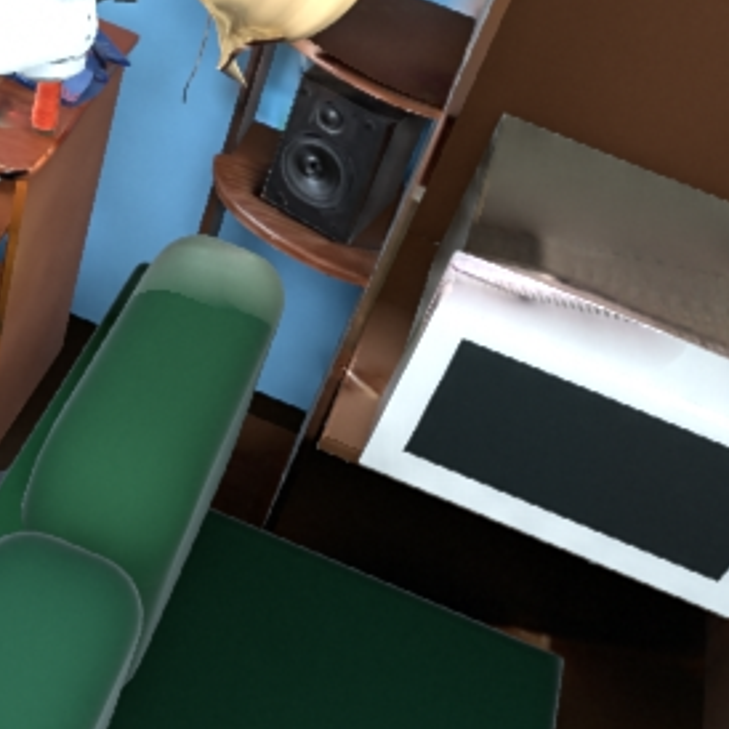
Question: What's the camera depth reading for the boxy appliance seen at <669, 325>? Report lengths in centimeters. A rough figure will do. Number only.
Answer: 166

Question: Tell me the distance from the viewpoint to the point at <586, 379>. Report lengths in centimeters. A rough figure will do. Number only.
Answer: 155

Question: Determine whether the point at <299, 461> or the point at <517, 679> is closer to the camera.
Answer: point at <517, 679>

Question: Quick one: depth of the point at <118, 184>? Report lengths in centimeters. A rough figure will do. Number only.
Answer: 227

Question: Length of the straight line joining the point at <387, 544> and the point at <299, 461>? Report lengths in centimeters. A rough figure will do. Number only.
Answer: 40

